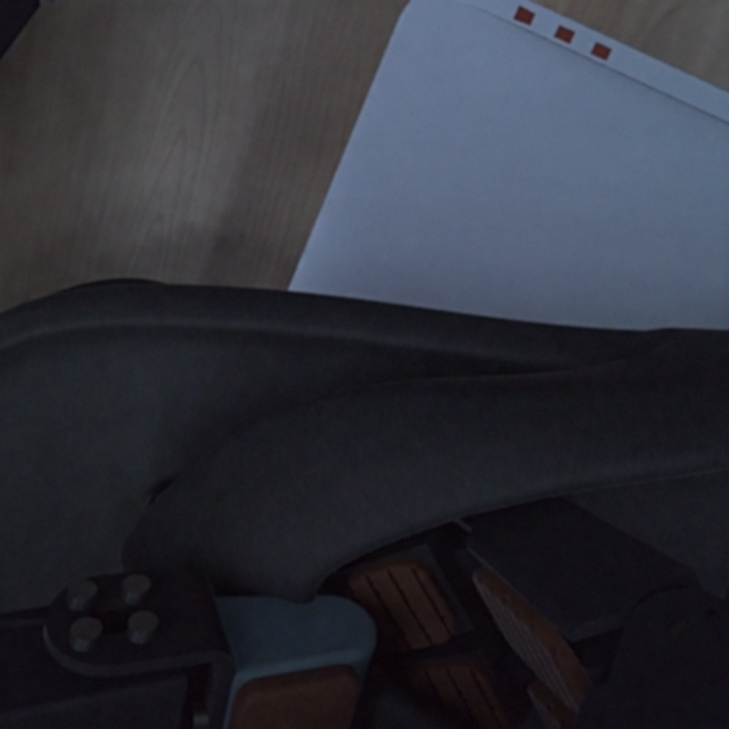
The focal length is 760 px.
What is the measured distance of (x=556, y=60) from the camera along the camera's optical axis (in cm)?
24.2

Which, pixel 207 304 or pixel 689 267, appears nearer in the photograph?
pixel 207 304

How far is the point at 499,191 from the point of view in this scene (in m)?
0.26

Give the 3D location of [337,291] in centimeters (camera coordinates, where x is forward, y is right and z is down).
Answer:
(27.2, -1.0, -2.6)

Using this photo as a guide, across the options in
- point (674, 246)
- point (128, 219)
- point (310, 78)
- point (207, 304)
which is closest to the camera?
point (207, 304)

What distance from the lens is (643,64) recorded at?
0.24m

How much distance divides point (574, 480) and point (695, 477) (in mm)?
59

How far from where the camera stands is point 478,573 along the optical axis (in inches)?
4.42

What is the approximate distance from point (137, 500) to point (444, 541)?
0.227ft

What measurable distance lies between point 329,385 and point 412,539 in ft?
0.14

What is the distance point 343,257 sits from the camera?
0.881 ft

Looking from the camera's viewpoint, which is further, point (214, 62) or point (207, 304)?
point (214, 62)

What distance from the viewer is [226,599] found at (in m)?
0.12

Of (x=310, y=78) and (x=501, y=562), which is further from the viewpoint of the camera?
(x=310, y=78)

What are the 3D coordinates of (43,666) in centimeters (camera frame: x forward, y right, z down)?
(9.7, -4.1, 3.8)

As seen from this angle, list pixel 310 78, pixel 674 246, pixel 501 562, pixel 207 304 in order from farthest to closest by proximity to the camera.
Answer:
pixel 310 78
pixel 674 246
pixel 207 304
pixel 501 562

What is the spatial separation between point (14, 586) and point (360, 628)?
0.09m

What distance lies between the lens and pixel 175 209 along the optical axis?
1.465ft

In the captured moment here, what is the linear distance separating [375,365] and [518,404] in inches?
1.55

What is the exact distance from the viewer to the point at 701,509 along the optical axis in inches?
6.39

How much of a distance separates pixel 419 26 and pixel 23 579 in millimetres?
196

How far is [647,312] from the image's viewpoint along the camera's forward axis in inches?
10.30

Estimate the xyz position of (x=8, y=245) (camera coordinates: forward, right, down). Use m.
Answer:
(0.465, -0.217, -0.073)
